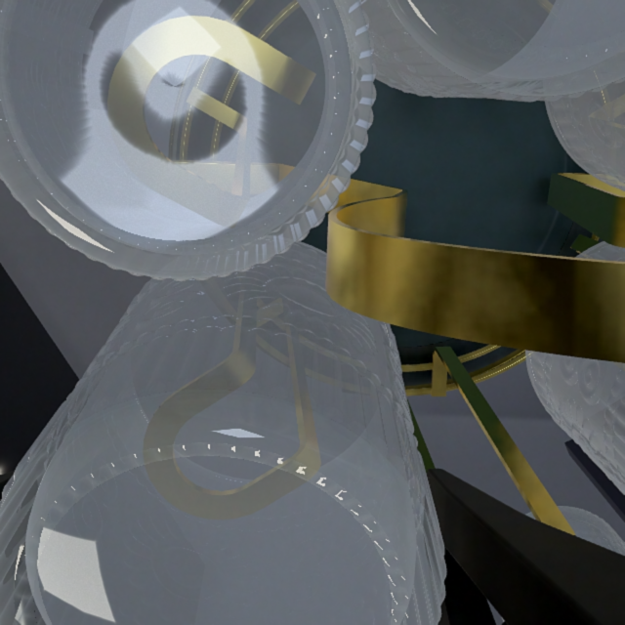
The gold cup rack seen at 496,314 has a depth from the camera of 8.2 centimeters.
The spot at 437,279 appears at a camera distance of 8.4 centimeters.
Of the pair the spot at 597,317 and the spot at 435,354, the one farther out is the spot at 435,354.
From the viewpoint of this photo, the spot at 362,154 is 27.2 centimeters away.
